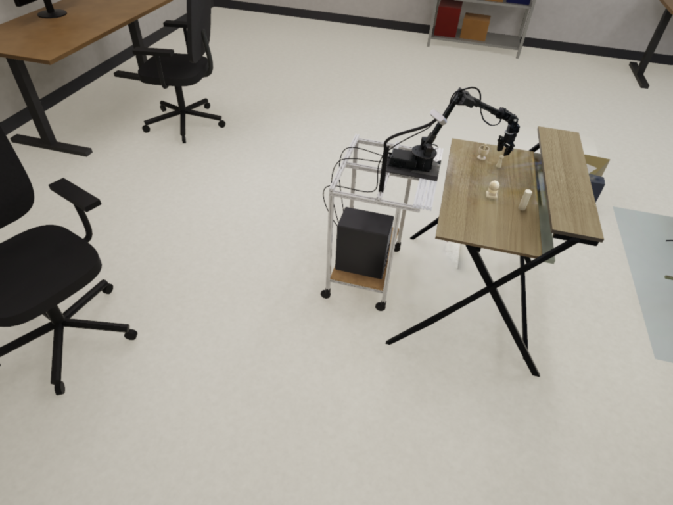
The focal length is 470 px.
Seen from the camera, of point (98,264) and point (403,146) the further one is point (403,146).
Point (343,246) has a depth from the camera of 2.3m.
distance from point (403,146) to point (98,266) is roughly 1.5m
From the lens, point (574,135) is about 2.2m away.
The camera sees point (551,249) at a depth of 1.8m.
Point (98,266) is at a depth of 2.0m.
